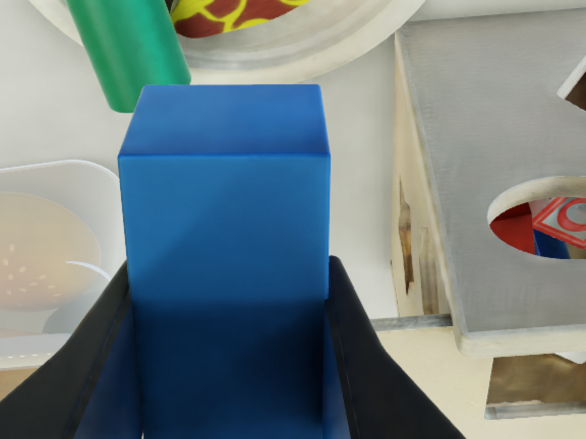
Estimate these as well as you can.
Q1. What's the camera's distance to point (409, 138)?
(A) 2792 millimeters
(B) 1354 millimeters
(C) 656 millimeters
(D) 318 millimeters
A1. D

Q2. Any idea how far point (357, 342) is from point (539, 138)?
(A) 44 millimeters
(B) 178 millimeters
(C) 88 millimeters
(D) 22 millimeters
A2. B

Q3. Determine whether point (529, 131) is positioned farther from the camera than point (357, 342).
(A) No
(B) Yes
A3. B

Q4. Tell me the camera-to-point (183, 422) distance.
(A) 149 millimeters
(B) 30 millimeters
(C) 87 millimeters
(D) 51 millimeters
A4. A

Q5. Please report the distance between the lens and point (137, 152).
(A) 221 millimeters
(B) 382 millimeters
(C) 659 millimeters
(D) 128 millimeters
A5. D

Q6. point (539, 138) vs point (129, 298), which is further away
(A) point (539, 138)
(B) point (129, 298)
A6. A

